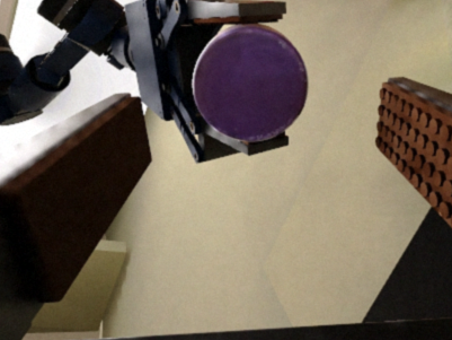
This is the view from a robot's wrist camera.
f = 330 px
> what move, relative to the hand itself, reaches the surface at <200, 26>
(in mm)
33 millimetres left, 22 millimetres up and 114 millimetres forward in the gripper frame.
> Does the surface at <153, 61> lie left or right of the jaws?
From what I can see, left.
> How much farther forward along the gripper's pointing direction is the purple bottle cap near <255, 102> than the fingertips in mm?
30 millimetres in the pointing direction.
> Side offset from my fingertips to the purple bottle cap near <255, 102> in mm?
Roughly 1 millimetre left for the purple bottle cap near <255, 102>.
